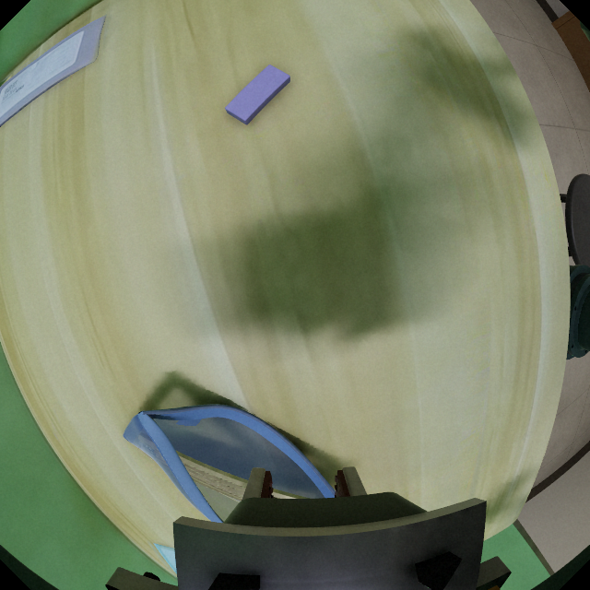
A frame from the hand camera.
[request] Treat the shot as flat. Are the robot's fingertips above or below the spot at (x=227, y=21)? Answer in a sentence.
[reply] The robot's fingertips appear below the spot at (x=227, y=21) in the shot.
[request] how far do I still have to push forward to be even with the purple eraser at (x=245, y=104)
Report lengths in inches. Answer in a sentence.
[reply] The gripper's remaining advance to be level with the purple eraser at (x=245, y=104) is 2.3 inches.
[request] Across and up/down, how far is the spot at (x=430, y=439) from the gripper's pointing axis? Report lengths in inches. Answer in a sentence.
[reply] The in-plane displacement from the gripper axis to the spot at (x=430, y=439) amounts to 5.2 inches right and 2.4 inches down.
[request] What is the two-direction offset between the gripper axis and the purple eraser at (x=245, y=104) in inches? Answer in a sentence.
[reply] The end effector points straight at the purple eraser at (x=245, y=104) after shifting 1.6 inches left and 8.7 inches up.
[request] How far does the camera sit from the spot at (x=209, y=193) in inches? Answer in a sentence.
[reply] Measured from the camera, the spot at (x=209, y=193) is 7.2 inches away.
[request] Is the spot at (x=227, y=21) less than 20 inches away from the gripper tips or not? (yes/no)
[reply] Yes.
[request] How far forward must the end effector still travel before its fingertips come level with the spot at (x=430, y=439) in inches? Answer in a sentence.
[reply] Projected onto the approach axis, the distance from the fingertips to the spot at (x=430, y=439) comes to 5.3 inches.
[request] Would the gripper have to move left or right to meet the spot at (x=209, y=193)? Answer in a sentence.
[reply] Relative to the end effector, the spot at (x=209, y=193) falls on the left.
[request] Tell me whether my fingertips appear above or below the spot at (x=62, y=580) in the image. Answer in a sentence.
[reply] The fingertips appear above the spot at (x=62, y=580) in the image.
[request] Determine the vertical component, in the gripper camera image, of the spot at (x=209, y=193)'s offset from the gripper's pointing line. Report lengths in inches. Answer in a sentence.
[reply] Relative to where the jaws point in the wrist view, the spot at (x=209, y=193) is 6.2 inches up.
